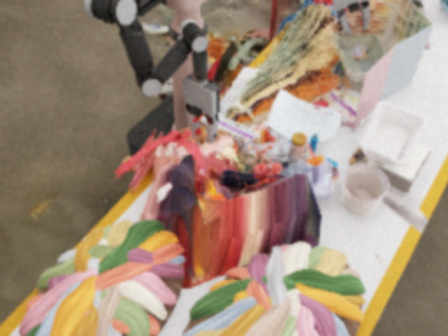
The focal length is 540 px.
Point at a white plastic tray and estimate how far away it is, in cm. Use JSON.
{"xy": [380, 136], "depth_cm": 216.7}
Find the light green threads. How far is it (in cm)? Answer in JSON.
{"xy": [297, 50], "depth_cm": 253.0}
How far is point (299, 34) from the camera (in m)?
2.576
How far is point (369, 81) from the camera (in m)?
2.116
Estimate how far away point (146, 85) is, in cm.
187.4
